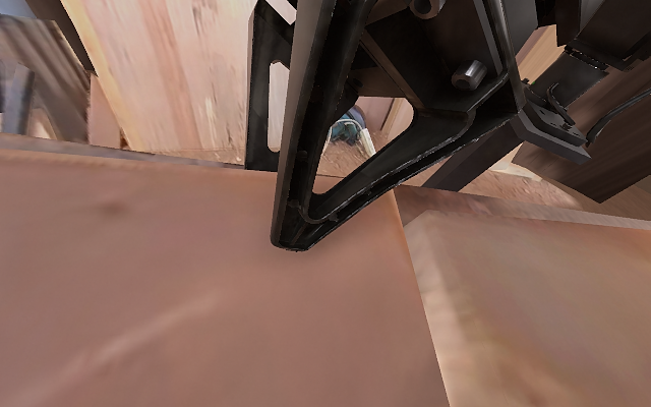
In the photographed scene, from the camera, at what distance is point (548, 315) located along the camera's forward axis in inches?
3.55

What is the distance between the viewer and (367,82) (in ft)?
0.315

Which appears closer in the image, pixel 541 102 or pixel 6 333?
pixel 6 333

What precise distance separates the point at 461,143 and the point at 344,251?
2.14 inches

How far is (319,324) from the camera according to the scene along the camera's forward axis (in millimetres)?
63

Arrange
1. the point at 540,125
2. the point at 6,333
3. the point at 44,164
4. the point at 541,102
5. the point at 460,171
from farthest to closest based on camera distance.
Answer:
the point at 460,171 > the point at 541,102 > the point at 540,125 > the point at 44,164 > the point at 6,333

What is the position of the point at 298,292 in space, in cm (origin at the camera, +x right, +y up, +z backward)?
(-0.9, -3.1, -6.7)

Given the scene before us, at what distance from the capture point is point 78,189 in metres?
0.068

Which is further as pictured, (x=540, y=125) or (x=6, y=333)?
(x=540, y=125)

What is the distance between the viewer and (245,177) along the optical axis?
88 mm

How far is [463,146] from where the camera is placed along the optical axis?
56mm

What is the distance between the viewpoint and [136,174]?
3.00 inches

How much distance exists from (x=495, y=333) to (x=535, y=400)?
2.0cm

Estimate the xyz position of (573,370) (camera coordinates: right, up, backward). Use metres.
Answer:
(0.100, -0.067, -0.078)

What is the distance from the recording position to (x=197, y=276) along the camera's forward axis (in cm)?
6.2

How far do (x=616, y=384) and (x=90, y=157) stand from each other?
230 mm

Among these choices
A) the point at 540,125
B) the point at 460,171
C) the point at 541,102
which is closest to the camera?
the point at 540,125

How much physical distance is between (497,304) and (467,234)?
35mm

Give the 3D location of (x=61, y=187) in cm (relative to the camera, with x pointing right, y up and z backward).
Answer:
(-9.1, 0.5, -6.7)

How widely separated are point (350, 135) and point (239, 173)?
1.097m

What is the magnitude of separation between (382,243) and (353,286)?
0.96 inches

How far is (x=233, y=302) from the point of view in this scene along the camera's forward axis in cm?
6.1

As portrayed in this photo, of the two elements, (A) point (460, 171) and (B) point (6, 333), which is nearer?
(B) point (6, 333)
